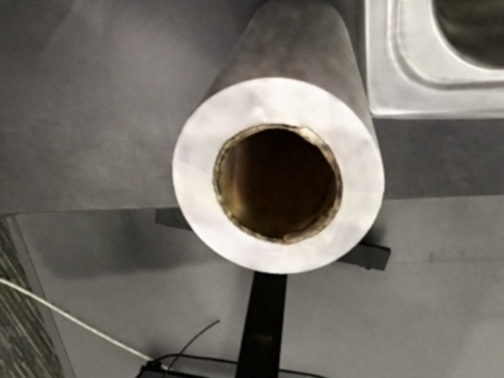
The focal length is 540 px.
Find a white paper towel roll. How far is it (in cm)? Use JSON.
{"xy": [254, 189], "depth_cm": 19.6}
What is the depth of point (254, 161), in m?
0.216
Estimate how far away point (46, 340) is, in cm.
162.5
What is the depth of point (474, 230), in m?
1.392
